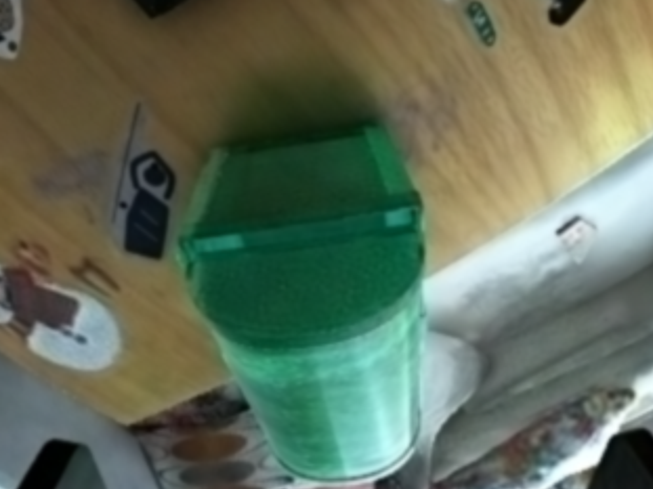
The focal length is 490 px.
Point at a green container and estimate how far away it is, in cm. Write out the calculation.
Pixel: (326, 387)
Edges: (210, 328), (424, 295)
Apparent size = √((424 - 210)² + (328 - 295)²) = 217 px
True size ≈ 6.7 cm
Distance = focal length × true size / apparent size = 490 × 6.7 / 217 = 15.1 cm
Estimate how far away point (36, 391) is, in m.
1.02
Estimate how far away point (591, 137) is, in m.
0.22
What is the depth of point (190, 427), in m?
1.06
